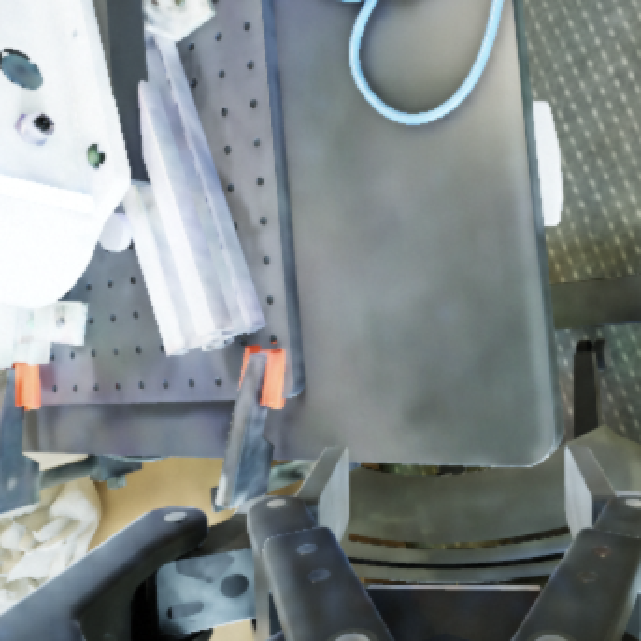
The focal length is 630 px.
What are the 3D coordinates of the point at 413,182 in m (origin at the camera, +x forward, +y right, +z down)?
(0.365, 0.057, -0.081)

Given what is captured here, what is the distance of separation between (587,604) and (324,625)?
36 mm

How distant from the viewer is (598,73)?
90.8 centimetres

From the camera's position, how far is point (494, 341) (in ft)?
1.111

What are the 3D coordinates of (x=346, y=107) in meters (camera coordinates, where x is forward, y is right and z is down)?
(0.391, 0.020, -0.132)

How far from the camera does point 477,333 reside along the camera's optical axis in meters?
0.345

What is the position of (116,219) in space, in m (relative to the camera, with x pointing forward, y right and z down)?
(0.430, -0.119, -0.064)

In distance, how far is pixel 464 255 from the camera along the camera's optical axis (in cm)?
34.7

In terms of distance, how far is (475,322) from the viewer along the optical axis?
0.345 m

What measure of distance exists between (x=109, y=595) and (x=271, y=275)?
31.4 cm

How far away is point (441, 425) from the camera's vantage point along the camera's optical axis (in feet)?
1.190

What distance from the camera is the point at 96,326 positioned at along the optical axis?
1.744 feet

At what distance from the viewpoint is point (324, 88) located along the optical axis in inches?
15.80

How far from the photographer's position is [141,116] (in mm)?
421
